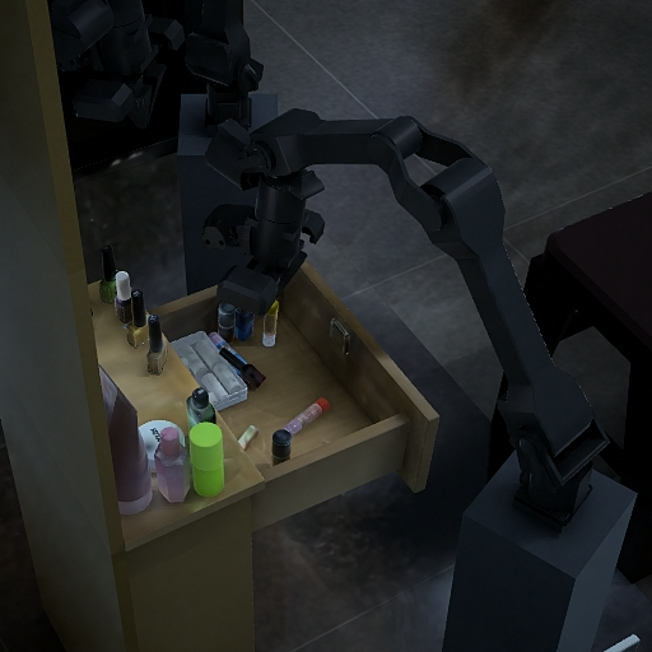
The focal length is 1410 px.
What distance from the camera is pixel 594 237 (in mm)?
2109

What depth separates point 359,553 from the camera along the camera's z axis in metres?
2.25

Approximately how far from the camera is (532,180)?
2.90m

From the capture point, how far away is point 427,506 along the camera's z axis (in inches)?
91.07

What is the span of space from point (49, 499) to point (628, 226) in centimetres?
96.2

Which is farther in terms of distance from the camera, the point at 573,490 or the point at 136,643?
the point at 136,643

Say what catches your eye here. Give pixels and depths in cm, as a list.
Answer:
- pink perfume bottle (167, 470): 148.5 cm

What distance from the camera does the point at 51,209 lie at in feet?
3.83

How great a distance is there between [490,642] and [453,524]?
25.00 inches

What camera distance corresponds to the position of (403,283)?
2.68 m

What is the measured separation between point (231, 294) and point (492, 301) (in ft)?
1.12

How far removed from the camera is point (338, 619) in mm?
2159

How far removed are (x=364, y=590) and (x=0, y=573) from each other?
57.1 cm

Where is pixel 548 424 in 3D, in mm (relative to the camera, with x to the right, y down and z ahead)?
(225, 100, 1429)

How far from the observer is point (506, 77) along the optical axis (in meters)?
3.16

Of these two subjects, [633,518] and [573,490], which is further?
[633,518]

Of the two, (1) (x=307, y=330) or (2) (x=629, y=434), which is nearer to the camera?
(1) (x=307, y=330)

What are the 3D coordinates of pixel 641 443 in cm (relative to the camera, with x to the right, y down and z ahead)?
(46.0, 17.2, 205.7)
